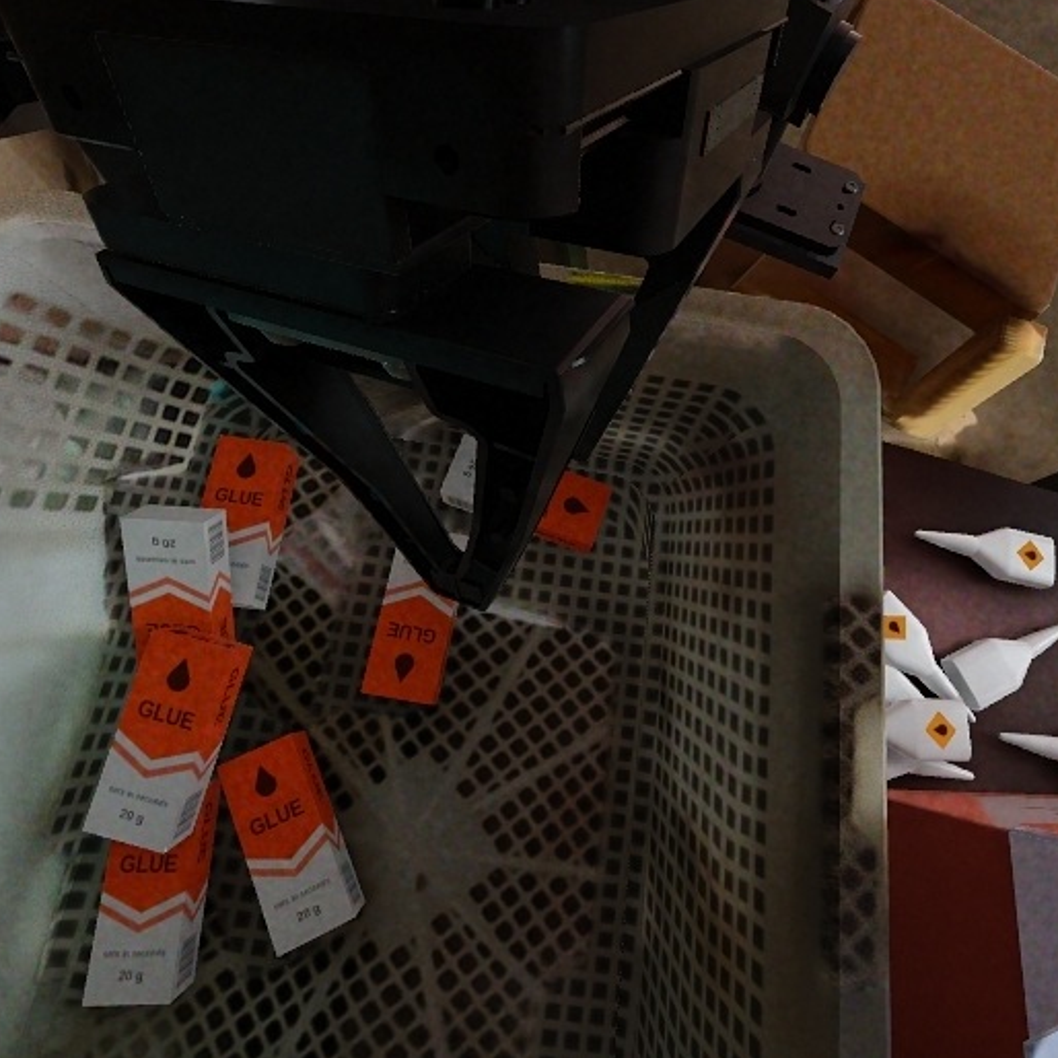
[INFO] the loose glue boxes seen at (318,890) major axis length: 93 millimeters
[INFO] proximity winner the loose orange box seen at (254,470) vs the loose glue boxes seen at (318,890): The loose glue boxes
